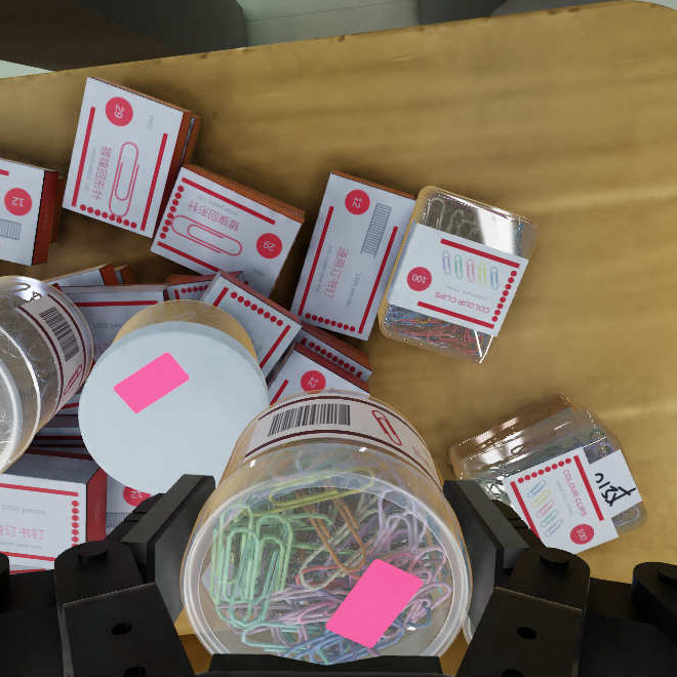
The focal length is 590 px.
(1) Camera distance of the paper clip carton seen at (x=207, y=217), in cm? Use a full sentence.
Solution: The distance between the lens and the paper clip carton seen at (x=207, y=217) is 24.1 cm.
(2) Estimate the camera's range to the staple carton seen at (x=354, y=271). I need it in cm. Use a full sentence.
Solution: The estimated depth of the staple carton seen at (x=354, y=271) from the camera is 26.3 cm.
(3) Tell me the distance from the viewpoint to the clear paper clip tub seen at (x=375, y=432). I need it in cm. Use a full sentence.
Solution: From where the picture was taken, the clear paper clip tub seen at (x=375, y=432) is about 13.3 cm away.
(4) depth of the spot at (x=271, y=376)
I need it in cm. Use a full sentence.
Solution: From the lens, the spot at (x=271, y=376) is about 26.6 cm away.
(5) At what distance from the camera does the spot at (x=605, y=550) appear, in cm? Tell me briefly.
Solution: The camera depth at the spot at (x=605, y=550) is 32.9 cm.
(6) How much distance separates the camera from the spot at (x=119, y=324), in cm? Tell me briefly.
Solution: The spot at (x=119, y=324) sits 24.2 cm from the camera.
